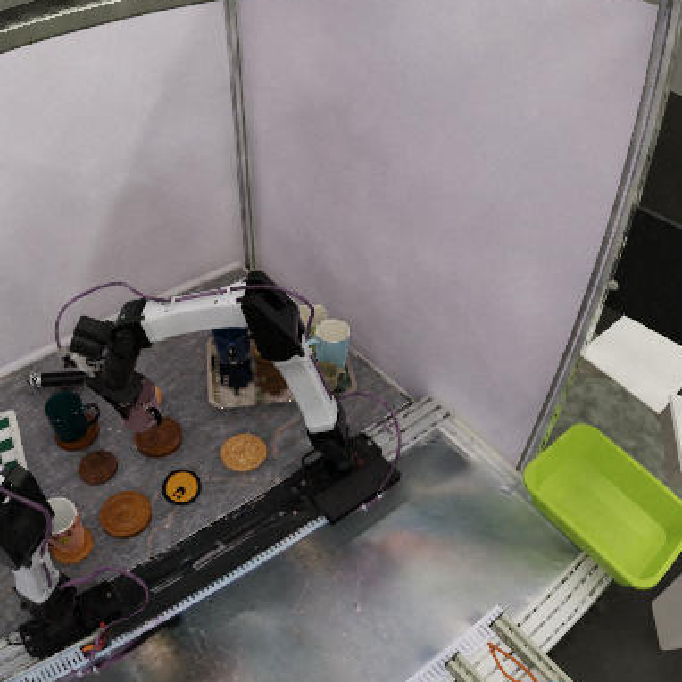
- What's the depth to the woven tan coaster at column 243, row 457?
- 1.22 m.
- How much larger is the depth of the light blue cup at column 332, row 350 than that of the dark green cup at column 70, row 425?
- 0.19 m.
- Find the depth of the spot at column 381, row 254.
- 1.33 m.
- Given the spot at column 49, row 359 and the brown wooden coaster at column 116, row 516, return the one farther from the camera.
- The spot at column 49, row 359.
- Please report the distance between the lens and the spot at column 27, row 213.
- 1.25 m.
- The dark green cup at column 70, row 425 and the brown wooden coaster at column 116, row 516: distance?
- 0.24 m.
